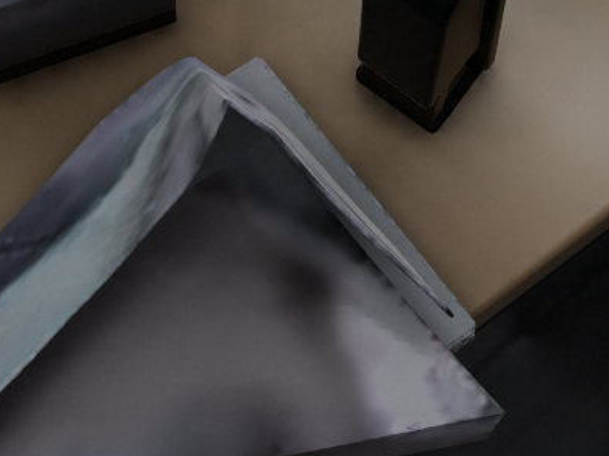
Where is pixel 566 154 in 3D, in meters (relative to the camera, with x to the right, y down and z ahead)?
(0.147, -0.041, 0.742)

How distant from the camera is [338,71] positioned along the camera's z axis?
758mm

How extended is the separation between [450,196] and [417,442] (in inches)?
5.92

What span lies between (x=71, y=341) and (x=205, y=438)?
0.091m

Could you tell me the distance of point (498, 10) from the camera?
680 millimetres

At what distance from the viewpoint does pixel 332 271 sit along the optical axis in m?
0.672

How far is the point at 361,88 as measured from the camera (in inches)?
29.71

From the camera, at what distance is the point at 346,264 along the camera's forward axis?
674mm

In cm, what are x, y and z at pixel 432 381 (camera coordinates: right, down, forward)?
(6.1, 7.3, 63.6)

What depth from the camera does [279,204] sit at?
0.697m

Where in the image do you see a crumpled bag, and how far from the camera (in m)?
(139, 150), 0.678 m

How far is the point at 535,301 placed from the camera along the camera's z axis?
1751 mm

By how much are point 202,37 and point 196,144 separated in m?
0.147

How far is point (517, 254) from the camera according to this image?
0.718m

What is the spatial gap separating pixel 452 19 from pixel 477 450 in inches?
44.28
